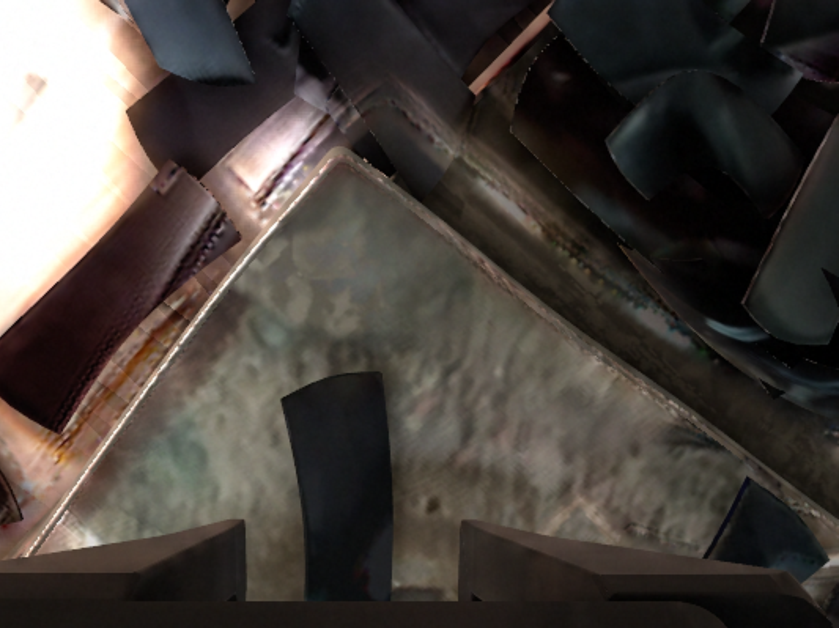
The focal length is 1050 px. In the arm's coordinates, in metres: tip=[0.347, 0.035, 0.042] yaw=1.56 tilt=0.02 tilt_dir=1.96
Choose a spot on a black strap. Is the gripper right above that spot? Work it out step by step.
Black strap: pixel (720, 132)
Going straight down, the gripper lands at: (349, 509)
Gap right in the image ≈ 0.061 m
Gap up in the image ≈ 0.066 m
Image right, in the arm's axes = (cos(yaw), sin(yaw)) = (cos(1.56), sin(1.56)) = (0.011, 1.000)
Image up, in the arm's axes = (-sin(yaw), cos(yaw)) = (-1.000, 0.011)
Move = gap right × image right + gap up × image up = 0.061 × (0.011, 1.000) + 0.066 × (-1.000, 0.011) = (-0.065, 0.062) m
Target = tip + move = (0.347, 0.035) + (-0.065, 0.062) = (0.282, 0.097) m
Length of the move = √((-0.065)² + 0.062²) = 0.090 m
Lined up (within 0.02 m)? 0.090 ≥ 0.02, so no
